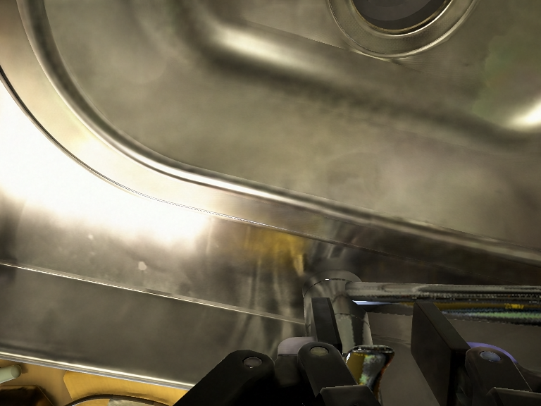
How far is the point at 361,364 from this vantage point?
16.9 centimetres

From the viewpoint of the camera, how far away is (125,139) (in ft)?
0.785

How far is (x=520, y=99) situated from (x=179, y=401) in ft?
1.273

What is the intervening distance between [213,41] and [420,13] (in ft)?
0.586

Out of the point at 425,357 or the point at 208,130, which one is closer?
the point at 425,357

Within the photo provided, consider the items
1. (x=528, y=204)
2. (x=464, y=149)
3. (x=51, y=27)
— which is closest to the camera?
(x=51, y=27)

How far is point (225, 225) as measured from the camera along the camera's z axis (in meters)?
0.276

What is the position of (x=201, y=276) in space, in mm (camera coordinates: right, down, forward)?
(-50, 53, 308)

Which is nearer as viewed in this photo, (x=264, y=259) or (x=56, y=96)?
(x=56, y=96)

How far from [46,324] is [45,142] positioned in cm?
12.4

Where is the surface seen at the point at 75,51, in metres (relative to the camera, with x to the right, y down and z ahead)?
(-0.104, -0.080, 0.225)

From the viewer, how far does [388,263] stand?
0.292 m

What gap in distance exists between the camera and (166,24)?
1.066 feet

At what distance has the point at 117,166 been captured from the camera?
0.808ft

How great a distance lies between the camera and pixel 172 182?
0.827ft

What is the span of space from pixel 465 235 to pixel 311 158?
0.113m

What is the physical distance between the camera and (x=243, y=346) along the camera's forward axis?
0.309 meters
